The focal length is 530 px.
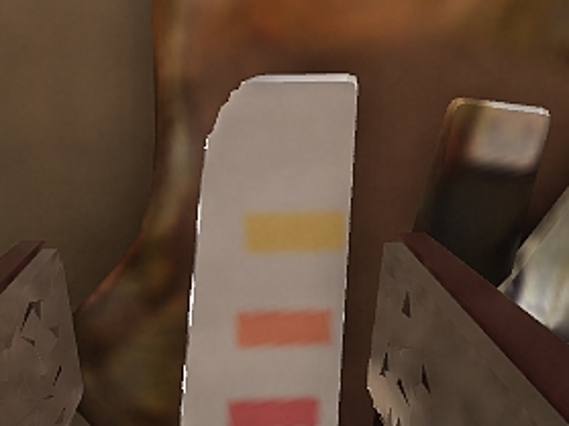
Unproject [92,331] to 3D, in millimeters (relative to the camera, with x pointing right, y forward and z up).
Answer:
(-31, 79, -19)

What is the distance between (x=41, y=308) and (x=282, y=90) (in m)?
0.045

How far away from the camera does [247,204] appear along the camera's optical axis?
8.1 cm

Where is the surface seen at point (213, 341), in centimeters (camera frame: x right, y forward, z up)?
(-1.2, 8.3, -2.1)

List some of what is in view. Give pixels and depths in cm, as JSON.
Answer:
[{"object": "black lighter", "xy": [484, 213], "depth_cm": 9.7}, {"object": "white rectangular block", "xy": [255, 255], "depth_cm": 8.2}]

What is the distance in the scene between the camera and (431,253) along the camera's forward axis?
6.3 centimetres

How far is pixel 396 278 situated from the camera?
2.47 inches

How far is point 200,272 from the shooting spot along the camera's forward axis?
8.1 centimetres

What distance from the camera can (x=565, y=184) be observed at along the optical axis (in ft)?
0.354

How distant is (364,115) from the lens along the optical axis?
0.093 metres

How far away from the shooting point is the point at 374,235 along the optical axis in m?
0.101

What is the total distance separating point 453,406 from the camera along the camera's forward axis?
46 mm
